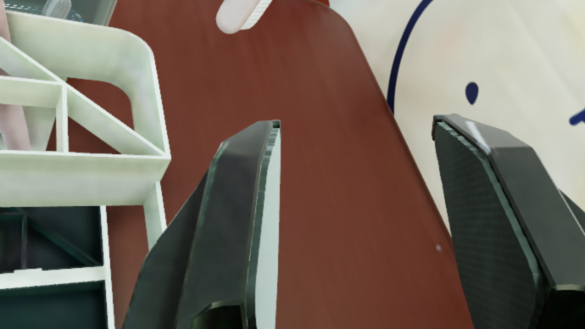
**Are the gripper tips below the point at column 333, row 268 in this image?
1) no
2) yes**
1) no

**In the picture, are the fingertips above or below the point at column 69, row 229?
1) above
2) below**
1) above

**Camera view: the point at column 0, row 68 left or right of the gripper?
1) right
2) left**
2) left

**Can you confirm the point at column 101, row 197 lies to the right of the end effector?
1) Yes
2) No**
2) No

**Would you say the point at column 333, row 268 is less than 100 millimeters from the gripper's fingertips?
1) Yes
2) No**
2) No

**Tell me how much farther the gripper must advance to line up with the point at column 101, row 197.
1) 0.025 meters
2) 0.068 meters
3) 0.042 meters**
2) 0.068 meters

